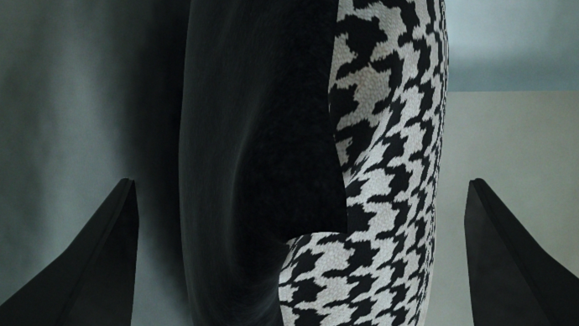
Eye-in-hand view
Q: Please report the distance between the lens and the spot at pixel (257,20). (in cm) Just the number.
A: 17.5
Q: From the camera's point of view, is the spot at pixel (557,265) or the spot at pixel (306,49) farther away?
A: spot at pixel (306,49)
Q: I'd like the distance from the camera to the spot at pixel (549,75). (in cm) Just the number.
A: 85.5
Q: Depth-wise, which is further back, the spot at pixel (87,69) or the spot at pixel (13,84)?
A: spot at pixel (87,69)
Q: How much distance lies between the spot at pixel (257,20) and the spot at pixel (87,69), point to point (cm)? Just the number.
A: 7.9
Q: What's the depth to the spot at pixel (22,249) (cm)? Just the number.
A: 18.6
